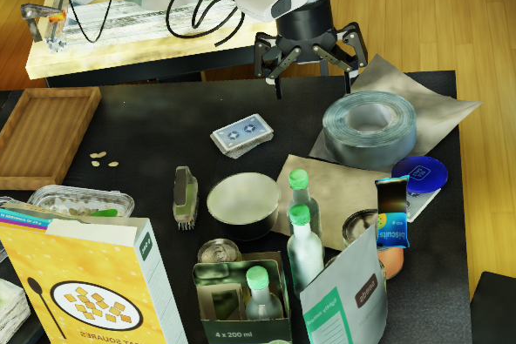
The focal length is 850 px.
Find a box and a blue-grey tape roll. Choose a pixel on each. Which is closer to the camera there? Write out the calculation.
Box: pixel (59, 260), depth ≈ 102.9 cm
Blue-grey tape roll: pixel (357, 107), depth ≈ 144.1 cm
Compare the depths: 102.9 < 144.1
Closer to the camera: box
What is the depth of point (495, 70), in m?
2.678
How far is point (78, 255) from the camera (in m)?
1.005
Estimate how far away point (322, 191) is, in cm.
136.9
